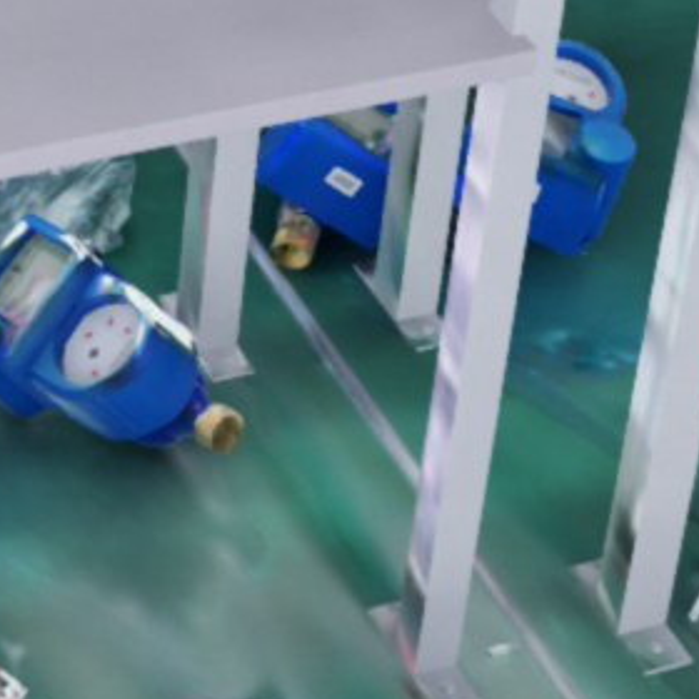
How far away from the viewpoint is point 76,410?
269.0cm

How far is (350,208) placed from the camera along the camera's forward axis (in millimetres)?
2894

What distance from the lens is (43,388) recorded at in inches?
105.72

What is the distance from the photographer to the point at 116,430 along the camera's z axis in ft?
8.852

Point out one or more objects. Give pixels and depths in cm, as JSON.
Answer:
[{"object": "blue water meter", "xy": [23, 353], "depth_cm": 268.6}]

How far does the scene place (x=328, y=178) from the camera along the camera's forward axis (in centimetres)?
287.7

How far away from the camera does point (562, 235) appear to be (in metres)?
2.901

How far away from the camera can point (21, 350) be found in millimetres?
2685

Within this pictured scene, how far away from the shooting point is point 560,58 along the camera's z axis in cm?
296.9
